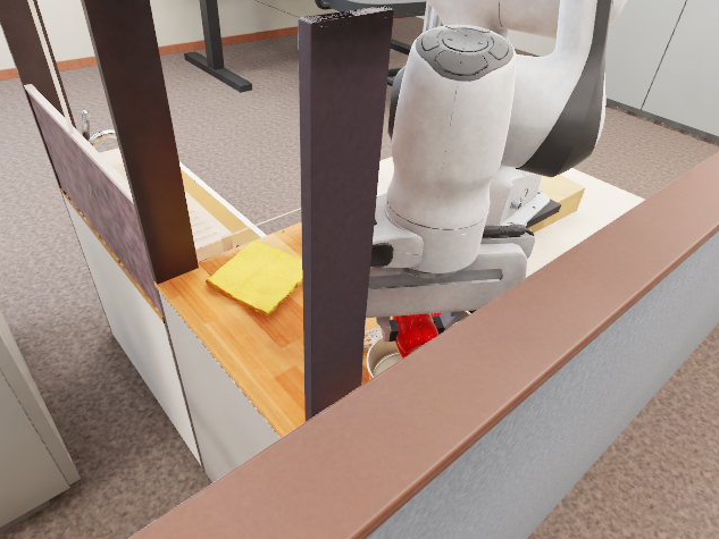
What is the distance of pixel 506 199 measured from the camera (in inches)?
29.87

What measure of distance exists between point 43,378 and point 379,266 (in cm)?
104.3

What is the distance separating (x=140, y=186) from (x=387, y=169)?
57.1 centimetres

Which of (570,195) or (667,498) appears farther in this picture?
(667,498)

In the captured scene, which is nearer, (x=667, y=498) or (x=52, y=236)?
(x=667, y=498)

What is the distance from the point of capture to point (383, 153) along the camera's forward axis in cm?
212.2

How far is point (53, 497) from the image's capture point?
93.5 cm

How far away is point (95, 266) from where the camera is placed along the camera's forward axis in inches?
41.01

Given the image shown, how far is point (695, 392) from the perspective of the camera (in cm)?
122.0

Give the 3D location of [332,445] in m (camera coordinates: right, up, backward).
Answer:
(-0.015, -0.096, -0.277)

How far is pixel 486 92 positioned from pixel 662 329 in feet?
1.520

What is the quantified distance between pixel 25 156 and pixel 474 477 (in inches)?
84.23

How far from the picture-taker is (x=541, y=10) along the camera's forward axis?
1.954 feet

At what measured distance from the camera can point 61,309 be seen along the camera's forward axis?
4.315 feet

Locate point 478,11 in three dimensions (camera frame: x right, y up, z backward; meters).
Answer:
(0.147, 0.318, -0.636)

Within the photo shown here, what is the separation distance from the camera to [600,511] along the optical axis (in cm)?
97.4

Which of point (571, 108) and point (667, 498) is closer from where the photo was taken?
point (571, 108)
